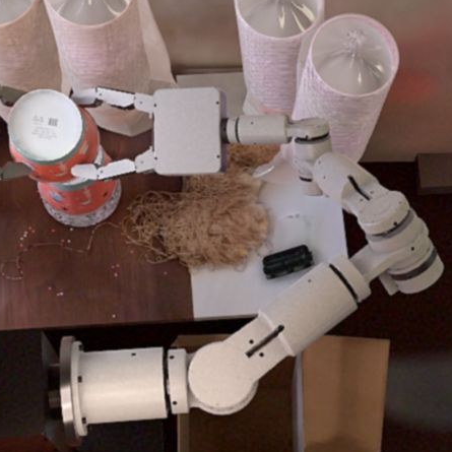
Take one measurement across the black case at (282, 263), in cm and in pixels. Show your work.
Actual size ~ 11.2 cm
Edges: (263, 270), (312, 254)
Apparent size = sqrt((312 - 263)**2 + (270 - 254)**2) = 52 px
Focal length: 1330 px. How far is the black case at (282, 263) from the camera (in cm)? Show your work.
Depth = focal length * actual size / apparent size = 1330 * 11.2 / 52 = 286.5 cm
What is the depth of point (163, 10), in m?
2.734
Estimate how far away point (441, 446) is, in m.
3.458
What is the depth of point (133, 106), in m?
2.439
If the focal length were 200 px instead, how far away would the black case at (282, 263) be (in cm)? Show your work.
Depth = focal length * actual size / apparent size = 200 * 11.2 / 52 = 43.1 cm
